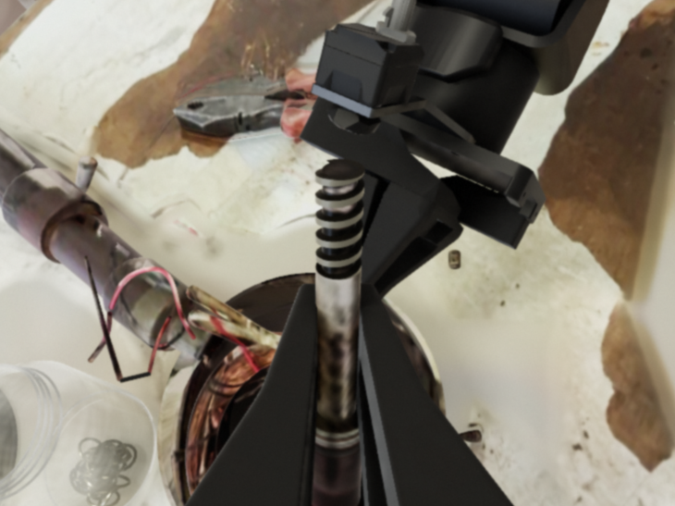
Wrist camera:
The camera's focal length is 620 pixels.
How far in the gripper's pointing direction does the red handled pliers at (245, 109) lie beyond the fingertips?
About 31.0 centimeters
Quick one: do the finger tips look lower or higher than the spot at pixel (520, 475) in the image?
Higher
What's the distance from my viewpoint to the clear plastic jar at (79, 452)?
About 30.9 centimeters
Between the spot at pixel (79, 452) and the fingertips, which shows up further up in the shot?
The fingertips
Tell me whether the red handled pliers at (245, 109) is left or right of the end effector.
Left
